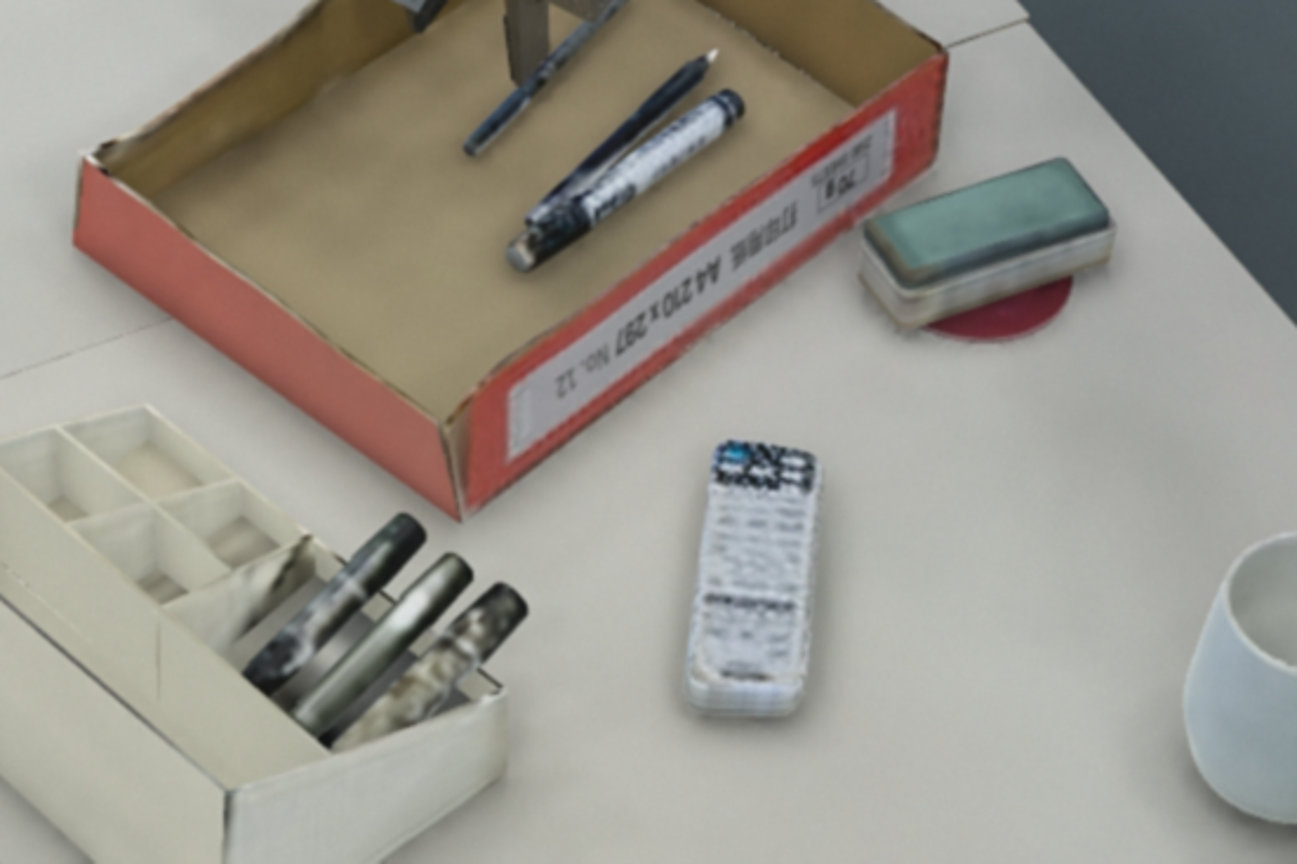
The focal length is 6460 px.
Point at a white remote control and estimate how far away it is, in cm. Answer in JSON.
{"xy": [733, 660], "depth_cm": 272.1}
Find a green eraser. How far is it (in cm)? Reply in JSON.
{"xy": [945, 236], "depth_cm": 288.8}
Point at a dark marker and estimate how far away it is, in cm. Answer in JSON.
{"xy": [307, 622], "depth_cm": 267.2}
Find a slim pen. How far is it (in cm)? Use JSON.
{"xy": [601, 163], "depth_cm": 294.6}
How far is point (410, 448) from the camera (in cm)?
278.5
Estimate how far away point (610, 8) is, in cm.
302.2
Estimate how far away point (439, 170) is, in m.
2.951
